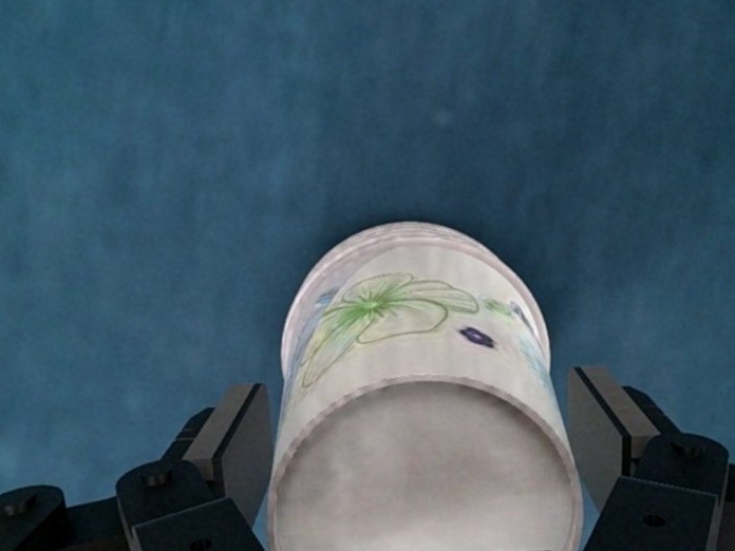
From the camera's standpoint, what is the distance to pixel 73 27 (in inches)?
7.73

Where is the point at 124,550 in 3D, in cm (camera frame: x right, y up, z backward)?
(-3.6, -4.0, -10.4)

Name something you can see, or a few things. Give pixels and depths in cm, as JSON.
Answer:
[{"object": "paper cup", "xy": [337, 282], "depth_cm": 17.2}]

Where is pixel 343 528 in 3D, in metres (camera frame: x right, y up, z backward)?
(-0.004, -0.043, -0.116)

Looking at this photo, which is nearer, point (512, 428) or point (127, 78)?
point (512, 428)

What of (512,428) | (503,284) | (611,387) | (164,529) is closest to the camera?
(164,529)

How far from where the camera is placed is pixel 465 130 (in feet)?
0.64

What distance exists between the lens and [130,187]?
20.5 centimetres

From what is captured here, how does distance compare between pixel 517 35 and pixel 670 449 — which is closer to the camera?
pixel 670 449

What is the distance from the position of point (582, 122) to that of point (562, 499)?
0.12 metres

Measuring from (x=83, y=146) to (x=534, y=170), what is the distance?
0.425 feet

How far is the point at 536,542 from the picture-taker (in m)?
0.12

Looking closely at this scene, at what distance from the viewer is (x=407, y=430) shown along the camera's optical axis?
0.368 feet

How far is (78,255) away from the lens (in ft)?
0.69

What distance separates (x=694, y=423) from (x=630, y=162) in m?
0.09

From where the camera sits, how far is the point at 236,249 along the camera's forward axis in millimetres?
207

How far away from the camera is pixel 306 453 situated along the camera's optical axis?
0.11 m

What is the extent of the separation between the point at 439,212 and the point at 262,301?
6.0 centimetres
